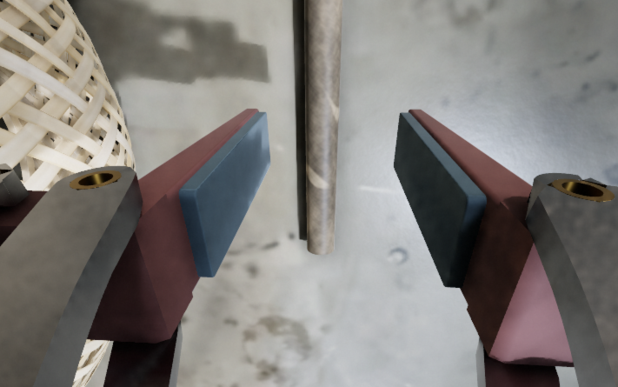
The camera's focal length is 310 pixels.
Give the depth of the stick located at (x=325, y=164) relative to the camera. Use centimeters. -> 20.5 cm
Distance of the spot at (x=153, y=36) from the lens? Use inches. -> 8.0 in
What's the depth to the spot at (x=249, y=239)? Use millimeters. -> 245 mm
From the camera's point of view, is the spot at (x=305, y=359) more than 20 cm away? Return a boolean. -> true
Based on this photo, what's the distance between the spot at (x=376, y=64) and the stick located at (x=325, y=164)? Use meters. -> 0.077 m
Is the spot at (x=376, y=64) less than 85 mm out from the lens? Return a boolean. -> false
